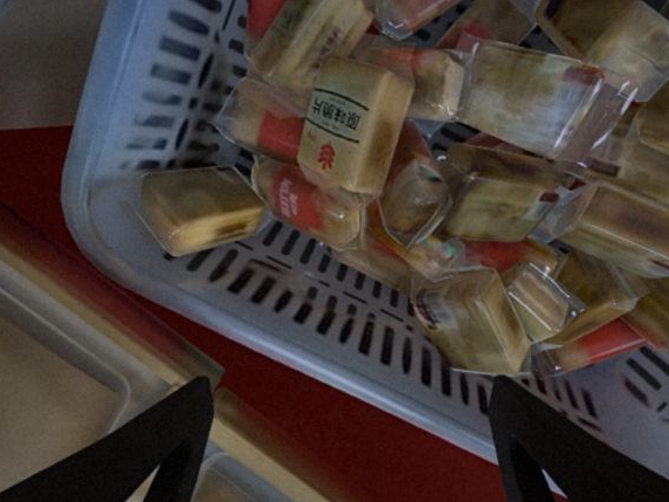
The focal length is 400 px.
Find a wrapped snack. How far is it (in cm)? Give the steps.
Pixel: (351, 129)
Endpoints: (331, 196), (380, 36)
Span in the image = √((380 − 331)² + (196 − 36)²) = 167 px
Physical span ≈ 9.2 cm
Distance = focal length × physical span / span in the image = 400 × 9.2 / 167 = 22.0 cm
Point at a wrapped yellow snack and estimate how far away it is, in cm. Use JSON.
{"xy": [287, 90], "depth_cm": 23.4}
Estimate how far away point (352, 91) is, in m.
0.213
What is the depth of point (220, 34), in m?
0.235
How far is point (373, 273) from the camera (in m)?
0.300
